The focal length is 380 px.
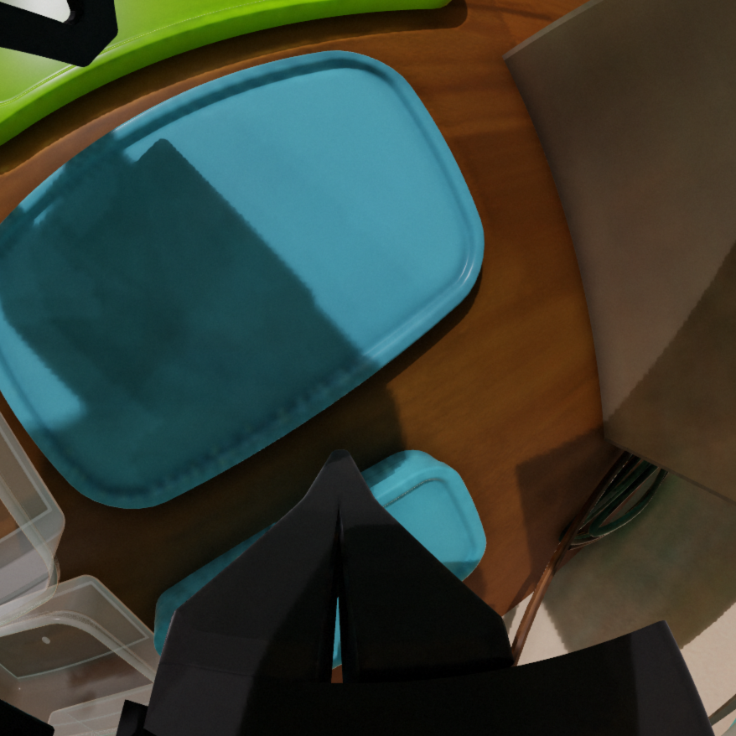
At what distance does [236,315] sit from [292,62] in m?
0.094

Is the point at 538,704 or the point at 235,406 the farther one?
the point at 235,406

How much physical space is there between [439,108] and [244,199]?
0.310 ft

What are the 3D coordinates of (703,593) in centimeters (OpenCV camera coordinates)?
(21.9, 14.5, 14.9)

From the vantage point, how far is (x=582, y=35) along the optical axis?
4.02 inches

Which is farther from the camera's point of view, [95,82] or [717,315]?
[717,315]

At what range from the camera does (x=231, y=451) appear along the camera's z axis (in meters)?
0.121

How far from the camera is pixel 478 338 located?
0.162 m

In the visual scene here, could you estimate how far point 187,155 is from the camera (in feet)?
0.334

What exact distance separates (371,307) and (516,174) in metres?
0.101

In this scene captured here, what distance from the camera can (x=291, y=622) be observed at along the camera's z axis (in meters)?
0.039

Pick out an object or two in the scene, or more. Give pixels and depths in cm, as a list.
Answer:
- large blue plastic lid [244,308]: 11.8 cm
- brown cable [530,614]: 16.1 cm

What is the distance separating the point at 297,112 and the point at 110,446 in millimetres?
132

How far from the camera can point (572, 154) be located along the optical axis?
148mm

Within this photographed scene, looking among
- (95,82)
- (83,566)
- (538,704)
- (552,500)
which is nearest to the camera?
(538,704)

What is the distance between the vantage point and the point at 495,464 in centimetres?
17.9

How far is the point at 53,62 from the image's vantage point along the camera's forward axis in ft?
0.228

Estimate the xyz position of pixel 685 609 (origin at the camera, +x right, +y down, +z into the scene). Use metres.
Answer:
(0.202, 0.151, 0.148)
